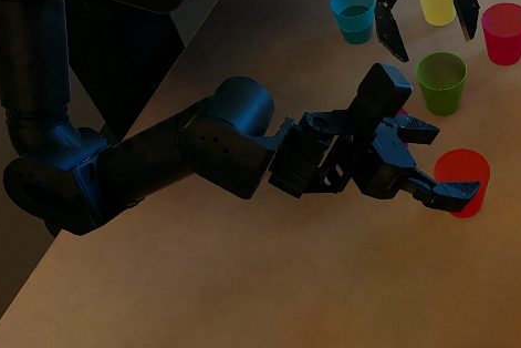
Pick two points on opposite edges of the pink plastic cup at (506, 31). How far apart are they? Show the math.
Real size ≈ 10.0 cm
Edge pixels: (506, 3), (506, 65)
Apparent size = 65 - 3 = 62 px
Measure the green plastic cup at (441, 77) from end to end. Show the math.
Real size ≈ 10.1 cm
Edge pixels: (441, 52), (441, 116)
Apparent size = 116 - 52 = 64 px
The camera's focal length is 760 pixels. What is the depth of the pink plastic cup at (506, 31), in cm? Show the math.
Depth = focal length × real size / apparent size = 760 × 10.0 / 62 = 122.6 cm
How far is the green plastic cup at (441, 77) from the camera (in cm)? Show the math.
Depth = focal length × real size / apparent size = 760 × 10.1 / 64 = 119.9 cm
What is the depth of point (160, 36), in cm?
146.0
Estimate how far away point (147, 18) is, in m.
1.409
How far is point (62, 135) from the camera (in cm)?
95.3
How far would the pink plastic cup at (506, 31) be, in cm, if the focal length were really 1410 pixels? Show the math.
Depth = focal length × real size / apparent size = 1410 × 10.0 / 62 = 227.4 cm
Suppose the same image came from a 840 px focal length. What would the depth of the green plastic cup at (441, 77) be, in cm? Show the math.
Depth = focal length × real size / apparent size = 840 × 10.1 / 64 = 132.6 cm
